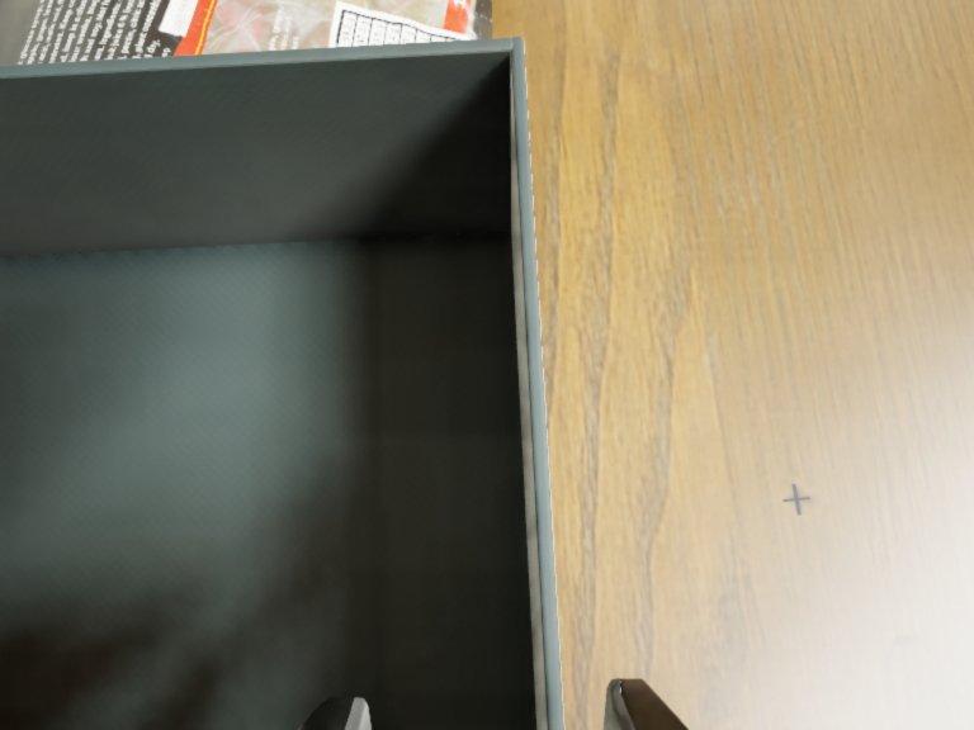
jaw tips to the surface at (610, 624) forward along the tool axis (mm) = 80
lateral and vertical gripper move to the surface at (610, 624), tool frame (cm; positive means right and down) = (+3.0, +5.2)
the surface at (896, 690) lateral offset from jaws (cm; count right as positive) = +9.4
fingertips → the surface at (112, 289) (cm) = 16.3
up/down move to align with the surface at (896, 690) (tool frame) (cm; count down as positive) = +6.2
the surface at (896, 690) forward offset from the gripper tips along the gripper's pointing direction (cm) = 6.9
